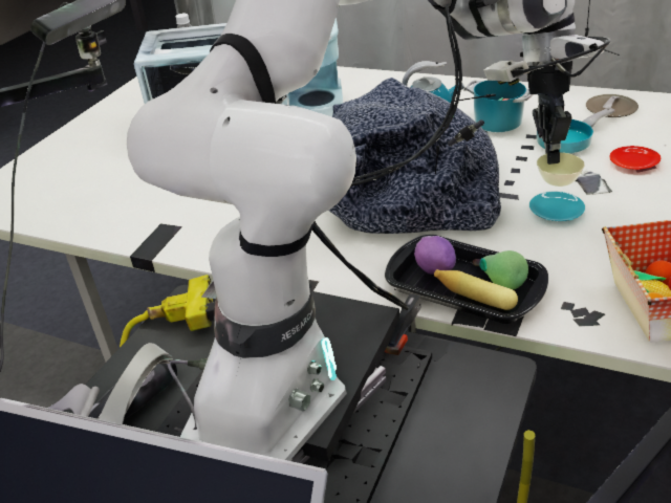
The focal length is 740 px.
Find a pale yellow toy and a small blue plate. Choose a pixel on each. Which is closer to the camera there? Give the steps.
Pale yellow toy: at (471, 291), depth ≈ 116.5 cm
Small blue plate: at (556, 208), depth ≈ 136.9 cm
Comparison: 116.5 < 136.9
Closer: pale yellow toy
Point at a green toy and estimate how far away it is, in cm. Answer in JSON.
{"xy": [511, 269], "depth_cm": 115.8}
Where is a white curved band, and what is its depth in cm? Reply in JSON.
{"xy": [121, 407], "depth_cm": 83.9}
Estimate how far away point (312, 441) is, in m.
0.889
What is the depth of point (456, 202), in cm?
132.9
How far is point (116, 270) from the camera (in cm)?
268.5
